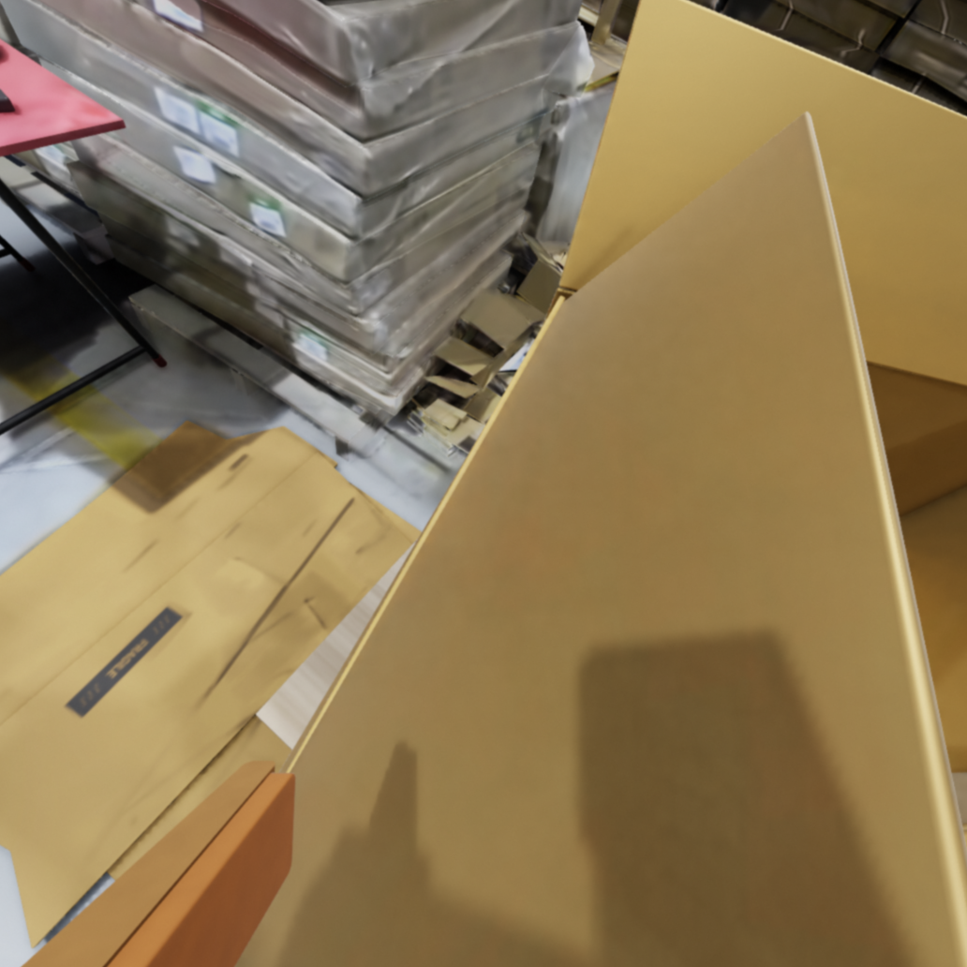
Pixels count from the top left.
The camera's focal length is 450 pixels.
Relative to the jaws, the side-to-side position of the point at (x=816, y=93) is 156 millimeters right.
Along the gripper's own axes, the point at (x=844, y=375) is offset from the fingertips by 57 millimeters right, 64 millimeters up and 16 millimeters forward.
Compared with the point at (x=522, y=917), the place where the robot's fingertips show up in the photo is higher.
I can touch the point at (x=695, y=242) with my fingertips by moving 67 millimeters right, 137 millimeters up and 102 millimeters forward.
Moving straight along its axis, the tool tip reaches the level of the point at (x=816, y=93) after 154 millimeters.
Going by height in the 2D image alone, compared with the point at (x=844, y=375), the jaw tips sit lower.
